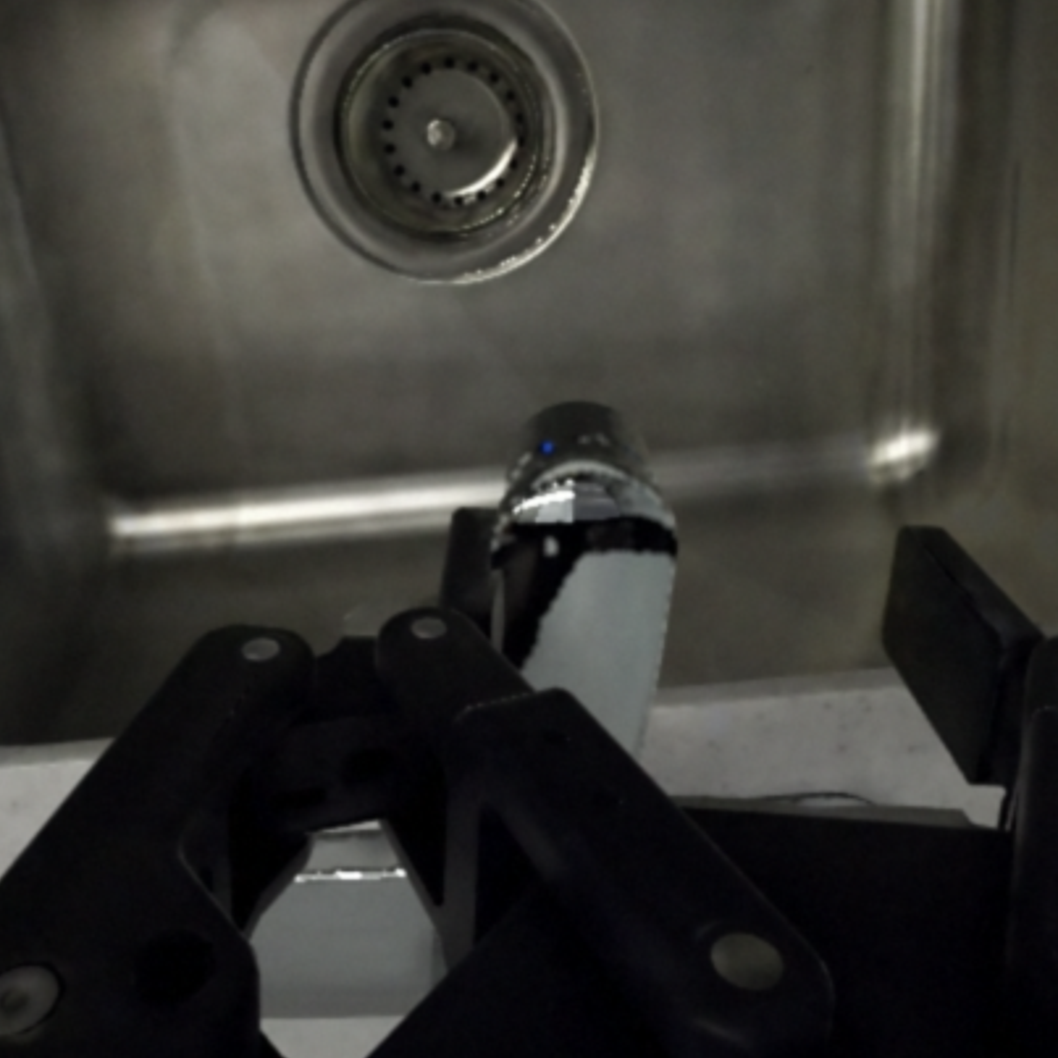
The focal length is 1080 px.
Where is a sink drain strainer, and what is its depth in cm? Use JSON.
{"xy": [447, 116], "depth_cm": 44.0}
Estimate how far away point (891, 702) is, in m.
0.32
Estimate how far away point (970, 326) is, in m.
0.42
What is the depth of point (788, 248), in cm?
43.0
